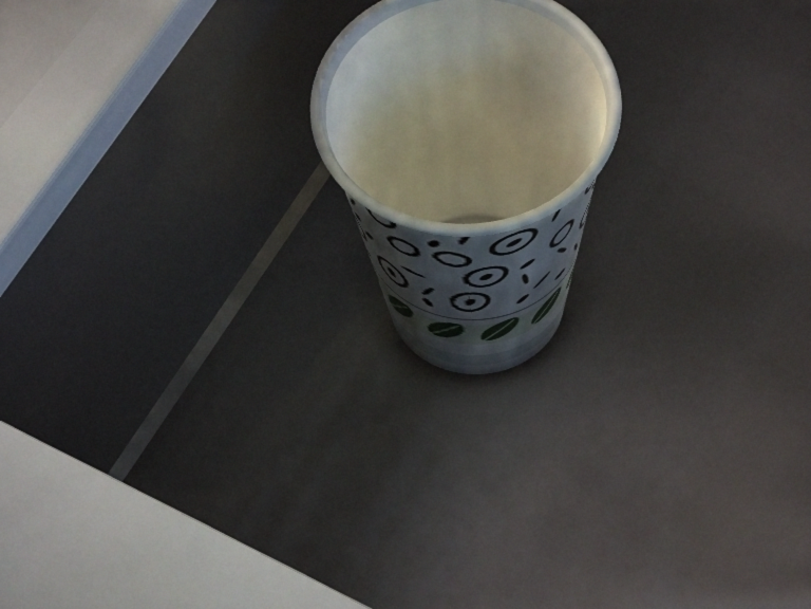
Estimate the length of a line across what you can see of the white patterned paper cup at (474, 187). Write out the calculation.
Physical size ≈ 7.1 cm
Endpoints: (341, 187), (594, 187)
Apparent size = 594 - 341 = 253 px
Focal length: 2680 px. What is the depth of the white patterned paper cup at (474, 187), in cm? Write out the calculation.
Distance = focal length · physical size / apparent size = 2680 · 7.1 / 253 = 75.2 cm
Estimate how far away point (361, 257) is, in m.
0.881
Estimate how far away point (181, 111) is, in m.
0.772
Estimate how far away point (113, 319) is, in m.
0.792
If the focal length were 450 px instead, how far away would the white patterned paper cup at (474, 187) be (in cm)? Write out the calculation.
Distance = focal length · physical size / apparent size = 450 · 7.1 / 253 = 12.6 cm
